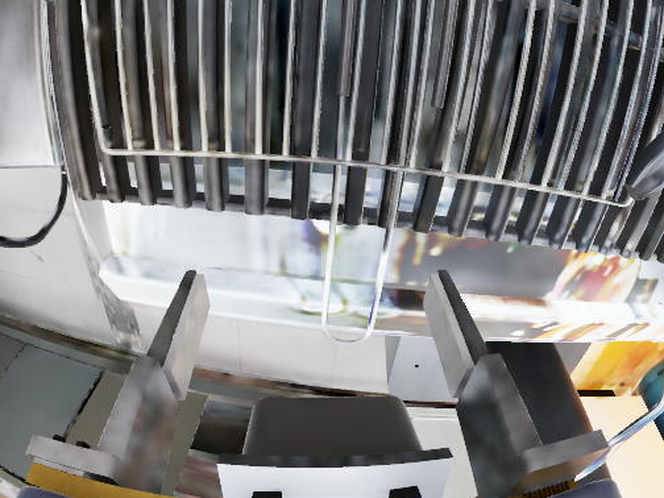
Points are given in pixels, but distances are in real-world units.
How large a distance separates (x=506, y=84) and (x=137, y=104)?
0.677 ft

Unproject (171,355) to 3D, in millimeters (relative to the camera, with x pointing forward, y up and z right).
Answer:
(106, -33, -50)

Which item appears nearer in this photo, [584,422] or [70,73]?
[70,73]

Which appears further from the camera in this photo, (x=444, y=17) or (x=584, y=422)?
(x=584, y=422)

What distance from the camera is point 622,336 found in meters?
0.310

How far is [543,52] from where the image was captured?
0.483ft

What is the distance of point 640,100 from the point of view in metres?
0.161

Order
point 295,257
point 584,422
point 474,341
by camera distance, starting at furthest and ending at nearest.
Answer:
point 584,422 > point 295,257 > point 474,341

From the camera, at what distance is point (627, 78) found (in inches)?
6.47

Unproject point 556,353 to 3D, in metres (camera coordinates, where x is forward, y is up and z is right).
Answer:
(0.684, -0.225, 0.485)

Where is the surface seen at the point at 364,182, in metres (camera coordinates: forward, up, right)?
(0.209, 0.038, 0.018)

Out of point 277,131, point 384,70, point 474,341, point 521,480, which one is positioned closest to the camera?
point 521,480

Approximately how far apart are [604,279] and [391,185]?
245 millimetres

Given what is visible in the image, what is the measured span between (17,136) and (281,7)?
41.4 centimetres

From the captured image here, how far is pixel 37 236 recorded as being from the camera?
0.528 meters

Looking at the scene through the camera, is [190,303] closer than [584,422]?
Yes

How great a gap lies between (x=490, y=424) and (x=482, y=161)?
14.9 centimetres

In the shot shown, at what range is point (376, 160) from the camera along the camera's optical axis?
0.248 m

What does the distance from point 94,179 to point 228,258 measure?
4.88 inches

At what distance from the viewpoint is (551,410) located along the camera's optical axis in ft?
1.848

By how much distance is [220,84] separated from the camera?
18.5cm

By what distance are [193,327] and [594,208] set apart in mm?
248

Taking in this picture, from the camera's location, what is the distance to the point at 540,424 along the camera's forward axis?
55.6 cm
